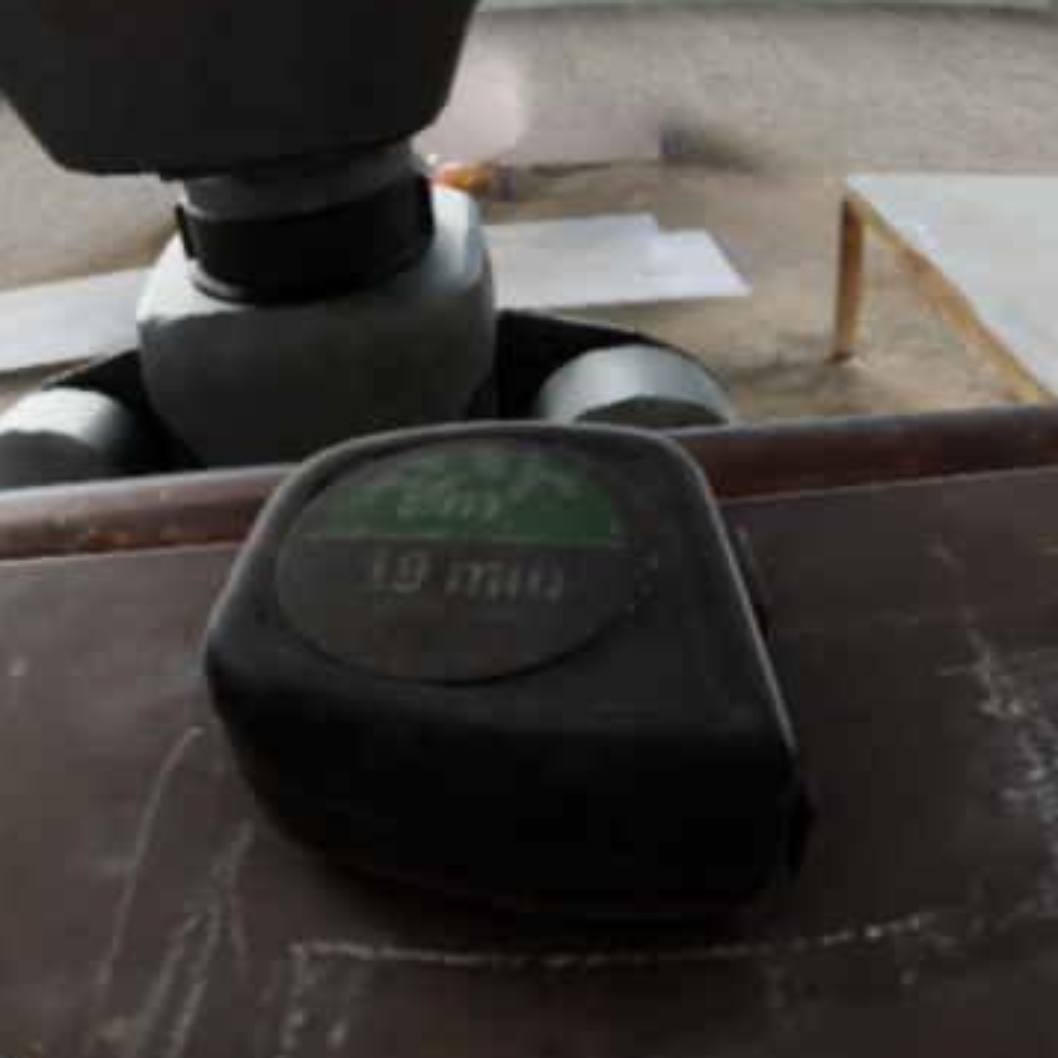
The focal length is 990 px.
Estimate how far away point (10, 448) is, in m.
0.34
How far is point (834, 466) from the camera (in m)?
0.21
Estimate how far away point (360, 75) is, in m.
0.26
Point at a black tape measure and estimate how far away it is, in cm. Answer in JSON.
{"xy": [511, 597], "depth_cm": 12.4}
